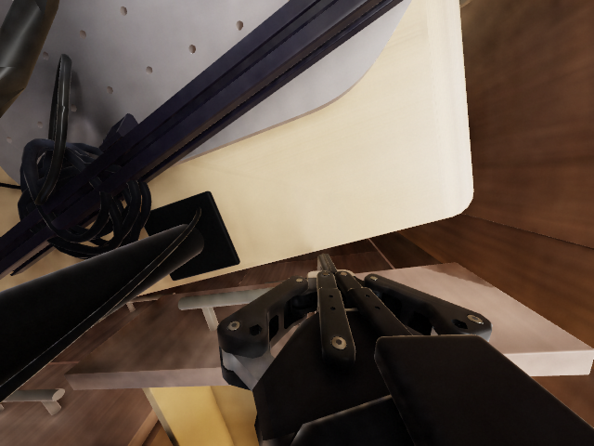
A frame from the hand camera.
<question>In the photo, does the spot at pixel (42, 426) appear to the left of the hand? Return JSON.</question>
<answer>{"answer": true}</answer>
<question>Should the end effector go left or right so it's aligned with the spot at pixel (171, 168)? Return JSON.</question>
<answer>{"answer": "left"}</answer>
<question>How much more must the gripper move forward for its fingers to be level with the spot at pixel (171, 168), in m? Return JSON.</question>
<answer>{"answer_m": 0.030}</answer>
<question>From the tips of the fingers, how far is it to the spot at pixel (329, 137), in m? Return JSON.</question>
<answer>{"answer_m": 0.113}</answer>
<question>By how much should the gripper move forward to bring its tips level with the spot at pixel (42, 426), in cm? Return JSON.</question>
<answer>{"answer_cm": 2.8}</answer>
